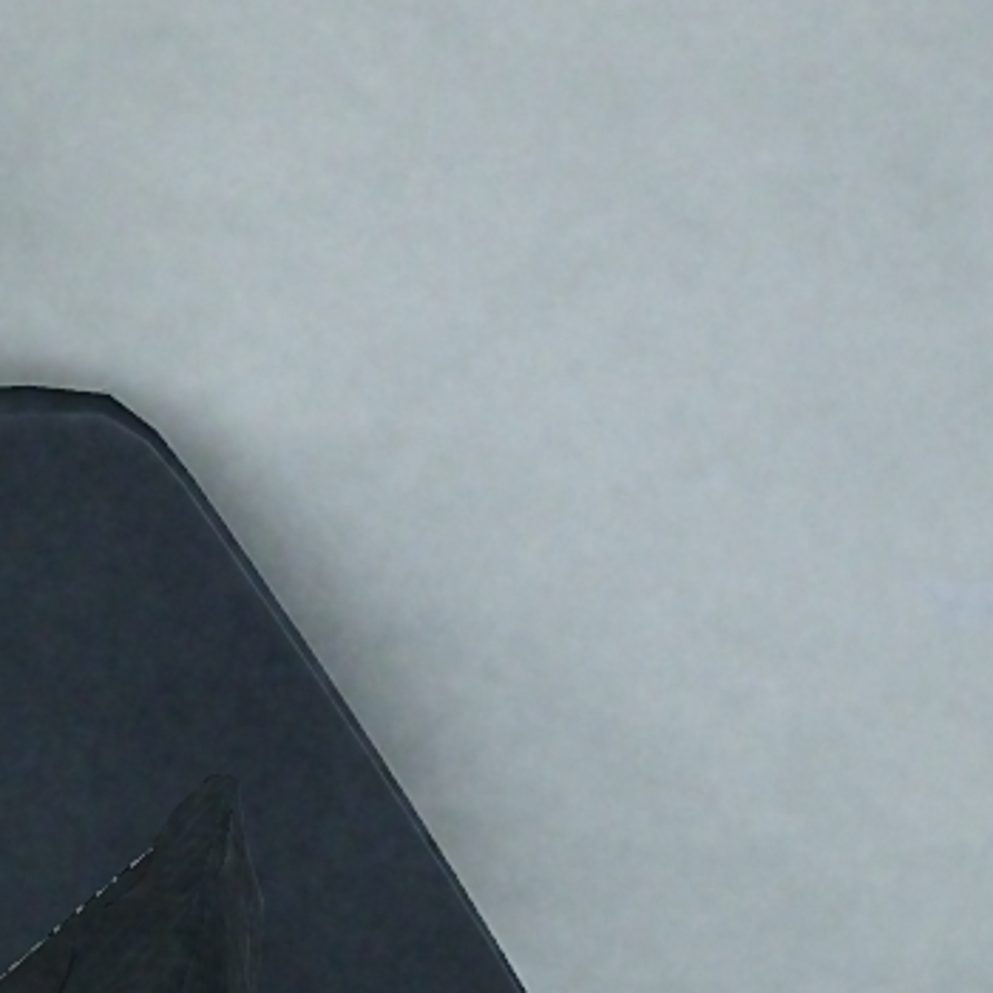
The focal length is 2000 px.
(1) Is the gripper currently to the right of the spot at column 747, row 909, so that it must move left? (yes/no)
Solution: No.
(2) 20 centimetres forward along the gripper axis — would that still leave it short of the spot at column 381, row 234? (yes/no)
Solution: No.
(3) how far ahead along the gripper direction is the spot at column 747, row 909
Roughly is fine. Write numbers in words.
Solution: Nine centimetres.
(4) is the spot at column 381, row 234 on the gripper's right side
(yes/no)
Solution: No.
